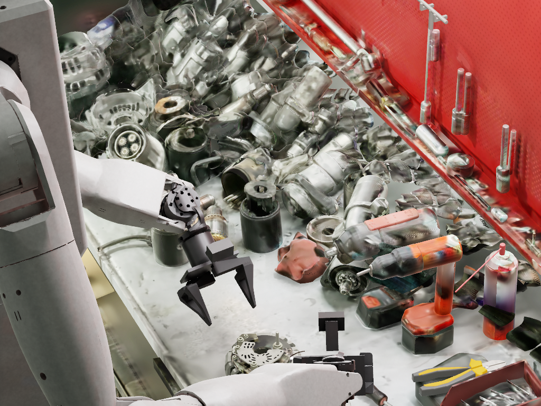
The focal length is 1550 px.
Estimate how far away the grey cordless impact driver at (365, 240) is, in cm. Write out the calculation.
Actual size ≈ 21.3 cm
Endpoints: (324, 253), (437, 218)
Size in pixels = √((437 − 324)² + (253 − 218)²) = 118 px
Depth = focal length × actual size / size in pixels = 1550 × 21.3 / 118 = 279.8 cm
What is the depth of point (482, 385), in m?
2.57
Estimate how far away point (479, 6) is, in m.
2.83
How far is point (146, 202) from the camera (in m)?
2.73
